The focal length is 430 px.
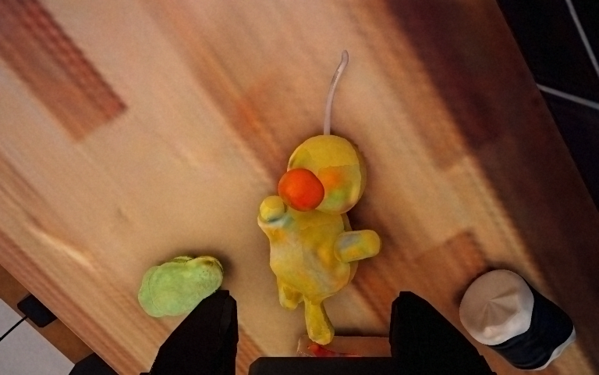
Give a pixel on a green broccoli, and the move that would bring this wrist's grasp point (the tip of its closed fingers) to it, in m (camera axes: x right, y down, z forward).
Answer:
(203,276), offset (-0.046, -0.004, 0.036)

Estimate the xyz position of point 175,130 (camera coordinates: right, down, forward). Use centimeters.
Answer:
(-5.2, -2.4, 18.0)

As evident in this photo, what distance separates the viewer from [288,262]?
16.8cm

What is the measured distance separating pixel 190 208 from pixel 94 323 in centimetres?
8.5

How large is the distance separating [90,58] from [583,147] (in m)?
0.193

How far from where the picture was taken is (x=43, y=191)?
19.2 centimetres

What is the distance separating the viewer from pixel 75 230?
7.84 inches

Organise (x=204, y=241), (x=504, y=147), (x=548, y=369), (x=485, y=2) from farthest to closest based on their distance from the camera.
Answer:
(x=548, y=369) > (x=204, y=241) > (x=504, y=147) > (x=485, y=2)

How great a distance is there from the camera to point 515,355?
0.179m

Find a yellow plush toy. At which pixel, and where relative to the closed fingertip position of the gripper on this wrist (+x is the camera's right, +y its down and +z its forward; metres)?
(316, 232), offset (0.002, -0.025, 0.015)

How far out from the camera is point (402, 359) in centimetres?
12.1

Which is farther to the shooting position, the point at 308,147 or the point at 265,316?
the point at 265,316

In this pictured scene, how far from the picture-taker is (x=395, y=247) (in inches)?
7.78

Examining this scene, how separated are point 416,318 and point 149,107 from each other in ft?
0.426

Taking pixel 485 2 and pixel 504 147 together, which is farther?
pixel 504 147

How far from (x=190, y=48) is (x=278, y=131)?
0.047 m

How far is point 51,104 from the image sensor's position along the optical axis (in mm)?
177

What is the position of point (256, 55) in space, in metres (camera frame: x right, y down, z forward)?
(-0.017, -0.052, 0.167)

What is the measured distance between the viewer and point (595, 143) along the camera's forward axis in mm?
150
